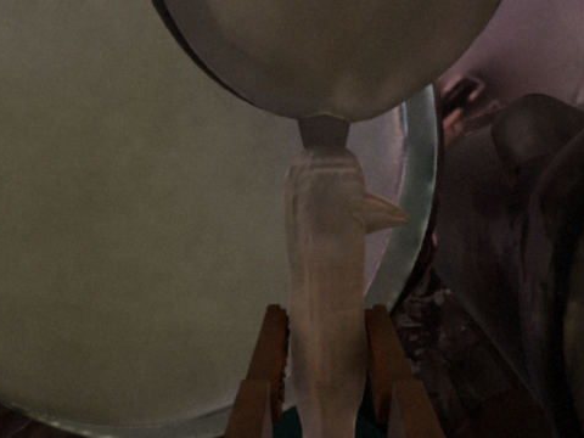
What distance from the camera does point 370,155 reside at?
8.14 inches

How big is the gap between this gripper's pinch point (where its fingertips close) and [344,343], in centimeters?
1.9

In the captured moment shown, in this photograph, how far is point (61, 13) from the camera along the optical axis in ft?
0.692

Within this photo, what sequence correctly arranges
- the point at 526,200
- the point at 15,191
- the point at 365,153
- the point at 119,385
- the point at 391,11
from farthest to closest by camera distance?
1. the point at 526,200
2. the point at 119,385
3. the point at 15,191
4. the point at 365,153
5. the point at 391,11

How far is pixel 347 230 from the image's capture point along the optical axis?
11.2 cm

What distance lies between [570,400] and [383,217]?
0.746 feet

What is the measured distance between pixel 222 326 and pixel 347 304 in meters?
0.138

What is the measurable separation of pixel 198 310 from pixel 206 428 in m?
0.092

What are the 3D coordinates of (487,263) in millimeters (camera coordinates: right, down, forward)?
(190, 43, 358)

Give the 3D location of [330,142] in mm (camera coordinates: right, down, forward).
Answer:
(12, -24, 119)

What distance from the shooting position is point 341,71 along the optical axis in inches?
4.43

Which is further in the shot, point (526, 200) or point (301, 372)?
point (526, 200)

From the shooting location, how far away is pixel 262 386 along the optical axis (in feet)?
0.308

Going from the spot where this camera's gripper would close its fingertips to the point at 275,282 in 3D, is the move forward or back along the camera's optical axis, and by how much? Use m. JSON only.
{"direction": "forward", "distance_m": 0.092}

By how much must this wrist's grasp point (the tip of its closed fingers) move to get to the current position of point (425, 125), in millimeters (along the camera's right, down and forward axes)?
(61, -87, 74)

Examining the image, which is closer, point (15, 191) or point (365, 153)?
point (365, 153)

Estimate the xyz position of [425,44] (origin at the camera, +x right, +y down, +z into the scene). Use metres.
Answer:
(0.038, -0.050, 0.106)

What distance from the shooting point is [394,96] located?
114mm

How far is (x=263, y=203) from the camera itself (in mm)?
213

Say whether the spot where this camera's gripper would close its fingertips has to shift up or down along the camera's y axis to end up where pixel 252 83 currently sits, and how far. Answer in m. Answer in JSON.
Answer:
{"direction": "up", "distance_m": 0.076}

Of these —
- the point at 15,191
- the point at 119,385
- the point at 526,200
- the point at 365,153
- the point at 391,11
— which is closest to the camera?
the point at 391,11

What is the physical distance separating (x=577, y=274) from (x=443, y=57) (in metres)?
0.175

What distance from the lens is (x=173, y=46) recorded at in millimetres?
204

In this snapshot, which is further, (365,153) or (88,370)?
(88,370)

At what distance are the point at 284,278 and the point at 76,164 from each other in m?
0.136

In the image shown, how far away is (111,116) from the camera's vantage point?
0.707ft
